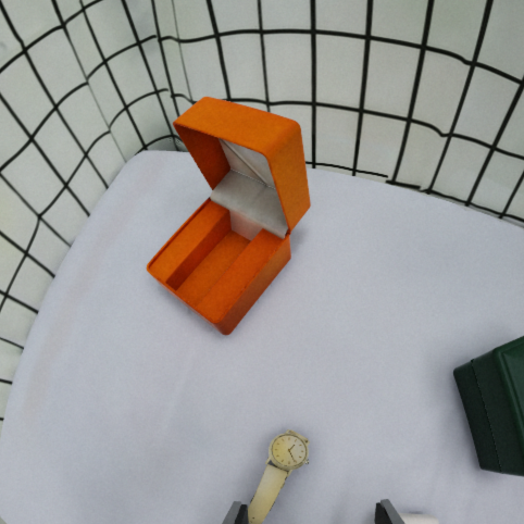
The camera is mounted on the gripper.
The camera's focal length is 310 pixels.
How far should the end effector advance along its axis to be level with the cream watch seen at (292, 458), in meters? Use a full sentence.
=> Moving straight along its axis, the tool tip reaches the level of the cream watch seen at (292, 458) after 0.086 m.
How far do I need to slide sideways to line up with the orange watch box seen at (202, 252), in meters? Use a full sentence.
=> In the left-right direction, the orange watch box seen at (202, 252) is displaced from the claw by 0.105 m left.
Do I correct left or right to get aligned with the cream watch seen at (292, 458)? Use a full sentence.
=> Relative to the gripper, the cream watch seen at (292, 458) is on the left.
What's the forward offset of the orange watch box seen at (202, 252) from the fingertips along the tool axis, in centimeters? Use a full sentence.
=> The orange watch box seen at (202, 252) lies ahead of the gripper tips, along the gripper axis, by 15.2 cm.
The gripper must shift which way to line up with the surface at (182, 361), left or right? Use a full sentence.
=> To bring the tool in line with the surface at (182, 361), nudge it left.
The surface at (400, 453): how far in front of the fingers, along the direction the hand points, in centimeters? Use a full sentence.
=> Looking down the gripper's axis, the fingertips are behind the surface at (400, 453) by 11.1 cm.
